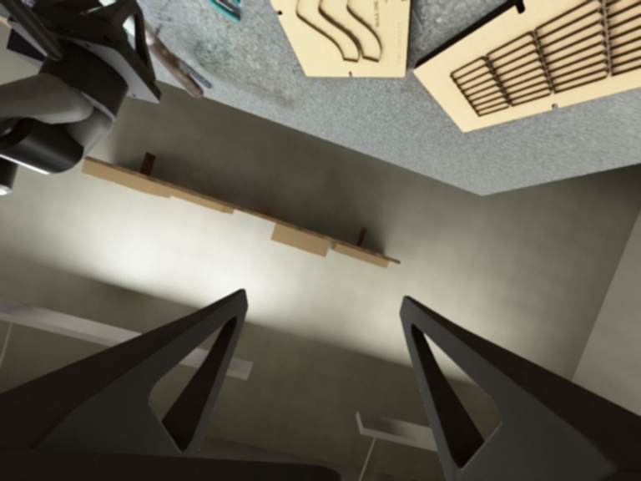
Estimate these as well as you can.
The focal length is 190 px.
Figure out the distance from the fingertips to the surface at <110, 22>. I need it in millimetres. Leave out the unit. 347
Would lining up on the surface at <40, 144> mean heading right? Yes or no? No.
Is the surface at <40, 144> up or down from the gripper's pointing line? up
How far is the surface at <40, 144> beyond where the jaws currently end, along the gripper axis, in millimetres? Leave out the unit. 117
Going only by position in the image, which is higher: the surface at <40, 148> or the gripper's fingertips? The surface at <40, 148>.
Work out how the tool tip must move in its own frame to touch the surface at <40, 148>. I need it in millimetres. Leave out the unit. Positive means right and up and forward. [-284, 80, 117]
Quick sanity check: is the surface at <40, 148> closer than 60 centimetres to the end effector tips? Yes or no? Yes.
